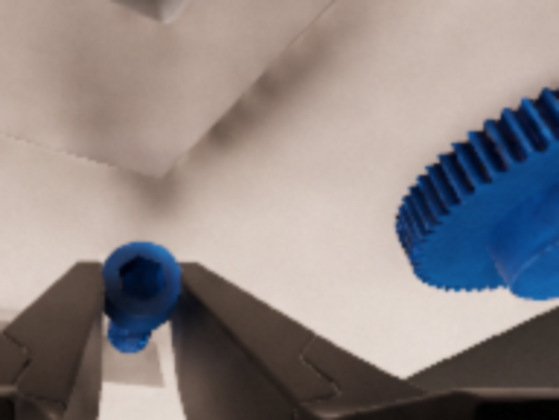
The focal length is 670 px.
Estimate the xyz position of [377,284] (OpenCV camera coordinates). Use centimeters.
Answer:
(2.1, 2.0, 18.1)

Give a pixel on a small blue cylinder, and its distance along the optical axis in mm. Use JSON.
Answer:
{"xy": [135, 313], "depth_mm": 97}

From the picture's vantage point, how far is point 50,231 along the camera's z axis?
0.120m

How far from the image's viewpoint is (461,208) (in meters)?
0.137

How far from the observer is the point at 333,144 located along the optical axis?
4.94 inches

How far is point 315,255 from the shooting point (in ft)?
0.519

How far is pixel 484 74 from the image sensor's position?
0.123 metres

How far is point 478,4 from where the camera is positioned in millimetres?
109

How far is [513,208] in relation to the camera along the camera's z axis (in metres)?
0.143

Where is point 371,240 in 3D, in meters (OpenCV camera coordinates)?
(0.017, 0.008, 0.160)

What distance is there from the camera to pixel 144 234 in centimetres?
13.0
